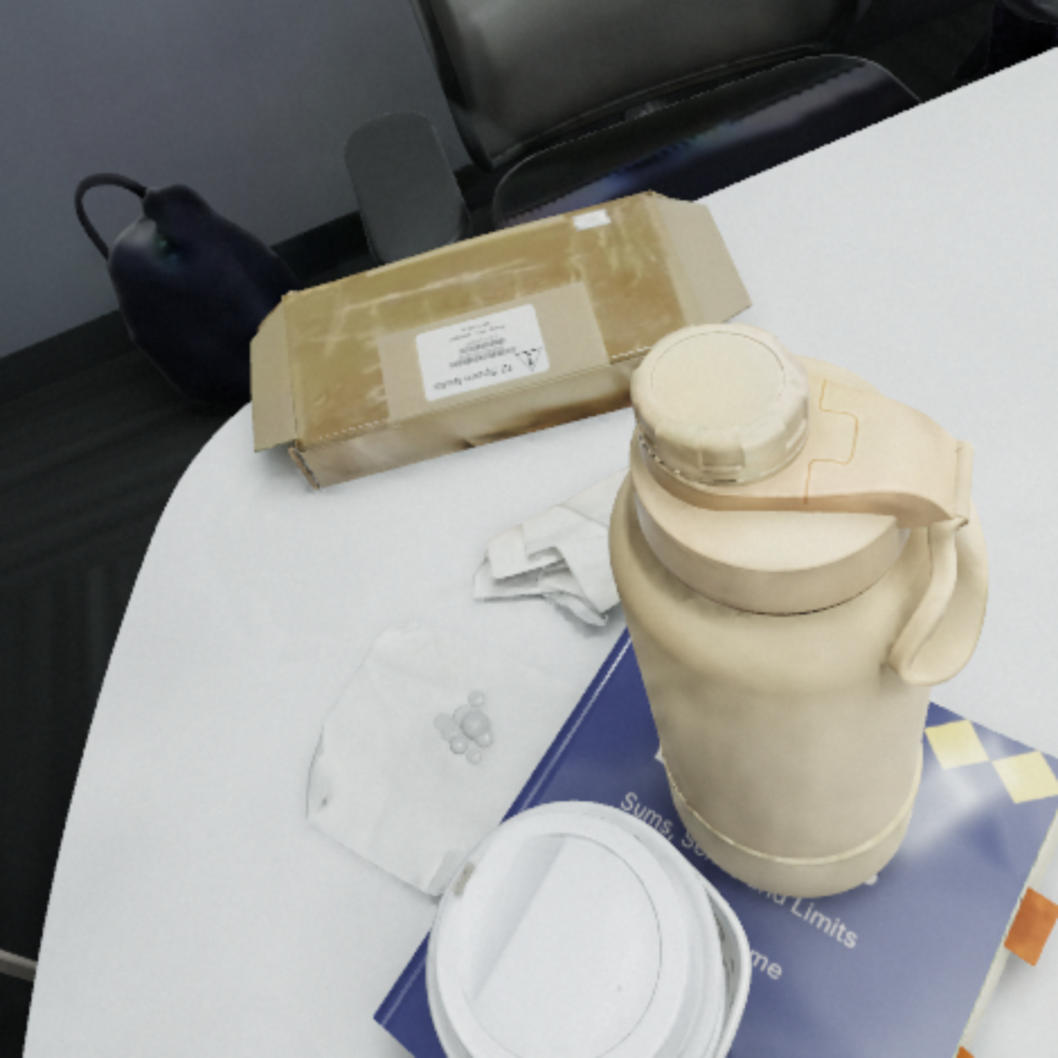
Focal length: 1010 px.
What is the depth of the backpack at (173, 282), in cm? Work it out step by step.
Real span ≈ 23.6 cm
Opposite edges: (128, 328), (234, 222)
Span in pixels = √((234 - 128)² + (328 - 222)²) = 150 px
Depth = focal length × real span / span in pixels = 1010 × 23.6 / 150 = 158.9 cm
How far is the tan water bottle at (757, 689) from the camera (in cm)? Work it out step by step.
Real span ≈ 8.1 cm
Opposite edges: (641, 676), (927, 709)
Span in pixels = √((927 - 641)² + (709 - 676)²) = 288 px
Depth = focal length × real span / span in pixels = 1010 × 8.1 / 288 = 28.4 cm
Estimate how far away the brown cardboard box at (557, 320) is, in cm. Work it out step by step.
Real span ≈ 31.3 cm
Opposite edges: (252, 401), (738, 273)
Span in pixels = √((738 - 252)² + (401 - 273)²) = 503 px
Depth = focal length × real span / span in pixels = 1010 × 31.3 / 503 = 62.8 cm
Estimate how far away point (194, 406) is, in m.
1.83
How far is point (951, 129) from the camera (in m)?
0.69
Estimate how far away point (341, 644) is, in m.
0.58
